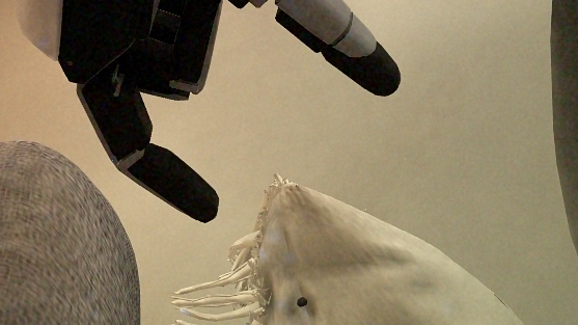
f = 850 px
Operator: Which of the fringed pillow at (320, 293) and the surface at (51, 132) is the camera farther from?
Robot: The surface at (51, 132) is more distant.
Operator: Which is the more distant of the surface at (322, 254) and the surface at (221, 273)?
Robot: I think the surface at (221, 273).
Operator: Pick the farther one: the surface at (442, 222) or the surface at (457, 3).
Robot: the surface at (457, 3)
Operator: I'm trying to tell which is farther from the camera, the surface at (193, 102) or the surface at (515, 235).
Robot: The surface at (193, 102) is further.
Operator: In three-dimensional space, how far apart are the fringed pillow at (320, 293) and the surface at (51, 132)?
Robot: Estimated: 1026 millimeters.
